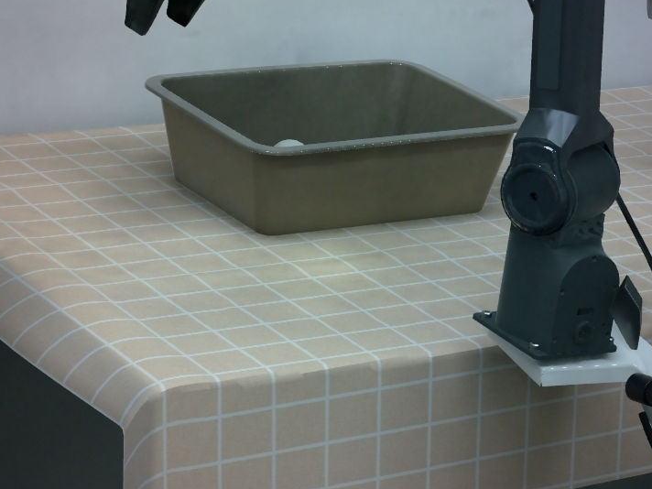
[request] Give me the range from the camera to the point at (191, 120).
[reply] 2.52 meters.
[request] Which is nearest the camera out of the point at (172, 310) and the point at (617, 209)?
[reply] The point at (172, 310).
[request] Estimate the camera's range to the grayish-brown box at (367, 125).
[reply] 2.71 meters.
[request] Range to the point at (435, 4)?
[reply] 2.89 meters.
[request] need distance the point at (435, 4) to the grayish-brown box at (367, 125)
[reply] 0.23 meters.
